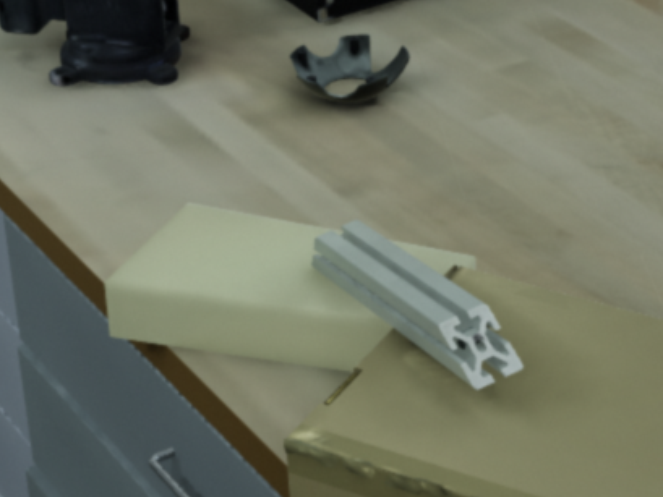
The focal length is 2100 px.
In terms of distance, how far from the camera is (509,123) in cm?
197.2

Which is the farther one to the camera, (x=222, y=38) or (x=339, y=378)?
(x=222, y=38)

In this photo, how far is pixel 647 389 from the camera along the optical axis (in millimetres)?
1443

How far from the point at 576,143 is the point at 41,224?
0.493m

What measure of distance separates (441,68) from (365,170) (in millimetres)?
217

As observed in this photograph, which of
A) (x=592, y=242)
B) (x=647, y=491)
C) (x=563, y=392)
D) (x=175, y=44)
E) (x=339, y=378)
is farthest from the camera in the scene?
(x=175, y=44)

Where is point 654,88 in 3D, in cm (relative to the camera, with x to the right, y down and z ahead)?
(31.0, -15.4, 202.3)

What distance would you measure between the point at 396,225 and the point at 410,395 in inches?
15.32

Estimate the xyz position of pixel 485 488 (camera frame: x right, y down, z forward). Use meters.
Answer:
(0.100, 0.155, 1.358)

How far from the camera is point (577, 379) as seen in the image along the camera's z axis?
145.6 centimetres

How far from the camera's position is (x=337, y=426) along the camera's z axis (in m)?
1.422

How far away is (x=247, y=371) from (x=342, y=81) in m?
0.504

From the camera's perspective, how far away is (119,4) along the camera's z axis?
2065 millimetres

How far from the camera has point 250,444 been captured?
5.180ft

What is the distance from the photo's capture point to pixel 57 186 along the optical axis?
1902mm

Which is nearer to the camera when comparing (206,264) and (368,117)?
(206,264)

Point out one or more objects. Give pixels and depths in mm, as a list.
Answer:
- silver metal bar (410,298): 1472 mm
- small dark grey bracket (310,70): 2054 mm

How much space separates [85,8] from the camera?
2.079 meters
